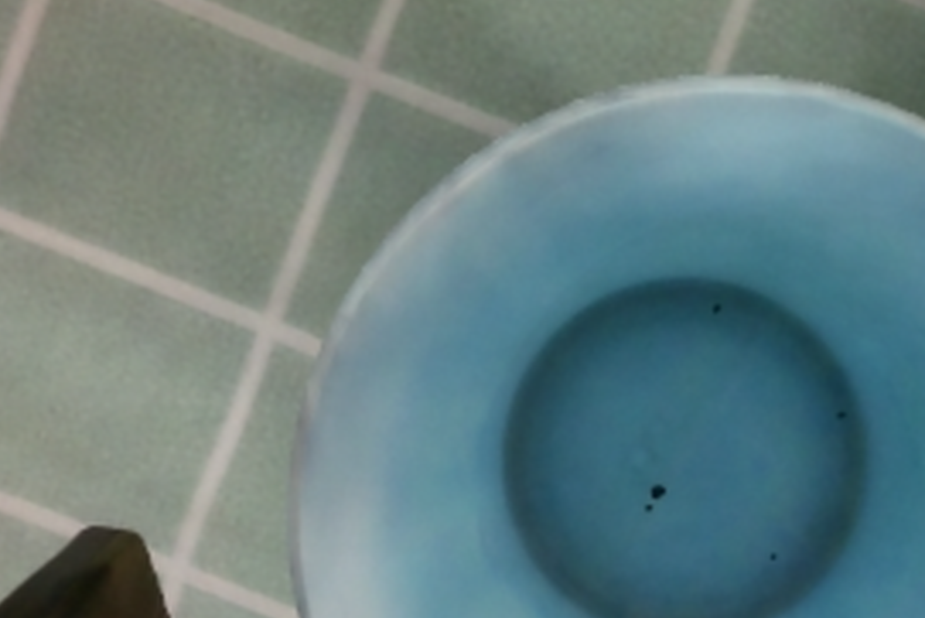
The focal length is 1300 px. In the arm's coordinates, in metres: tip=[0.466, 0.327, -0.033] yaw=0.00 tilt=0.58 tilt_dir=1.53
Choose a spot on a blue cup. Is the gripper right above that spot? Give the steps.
Blue cup: at (834, 548)
Where the gripper would land: (662, 512)
Gap right in the picture ≈ 0.025 m
Gap up in the picture ≈ -0.005 m
Picture right, in the arm's axes = (cos(yaw), sin(yaw)) = (cos(0.00), sin(0.00)) = (1.000, 0.000)
Picture up, in the arm's axes = (-sin(yaw), cos(yaw)) = (0.000, 1.000)
Move = gap right × picture right + gap up × picture up = 0.025 × (1.000, 0.000) + (-0.005) × (0.000, 1.000) = (0.025, -0.005) m
Target = tip + move = (0.466, 0.327) + (0.025, -0.005) = (0.491, 0.322) m
Distance to move = √(0.025² + (-0.005)²) = 0.025 m
Lined up (within 0.02 m)? 0.025 ≥ 0.02, so no
